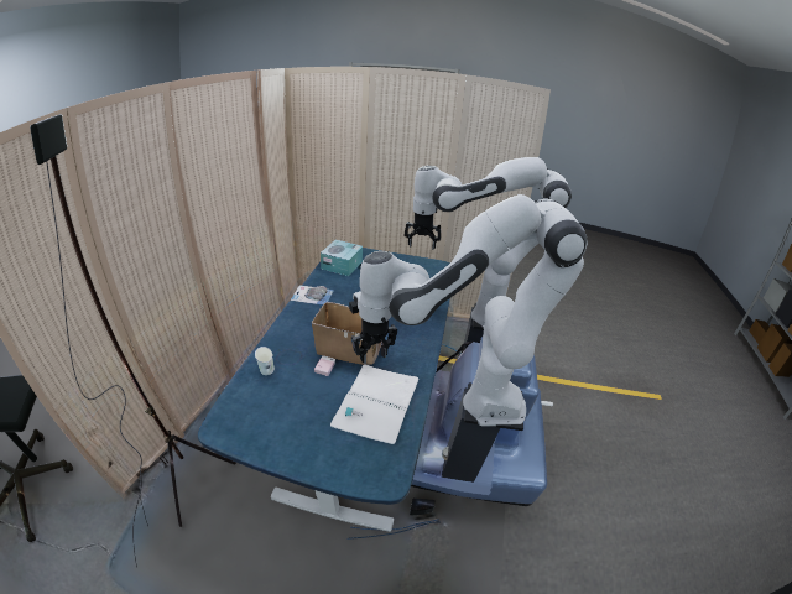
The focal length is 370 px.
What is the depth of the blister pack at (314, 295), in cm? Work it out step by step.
True size ≈ 17.7 cm
Edges: (293, 295), (331, 295)
Size in pixels = 331 - 293 = 38 px
Distance = focal length · true size / size in pixels = 370 · 17.7 / 38 = 172.3 cm
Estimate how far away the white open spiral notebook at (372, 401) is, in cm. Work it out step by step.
True size ≈ 20.6 cm
Edges: (347, 392), (404, 413)
Size in pixels = √((404 - 347)² + (413 - 392)²) = 61 px
Distance = focal length · true size / size in pixels = 370 · 20.6 / 61 = 125.0 cm
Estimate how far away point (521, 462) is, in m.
1.482
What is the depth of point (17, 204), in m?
0.705
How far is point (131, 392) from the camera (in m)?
1.370
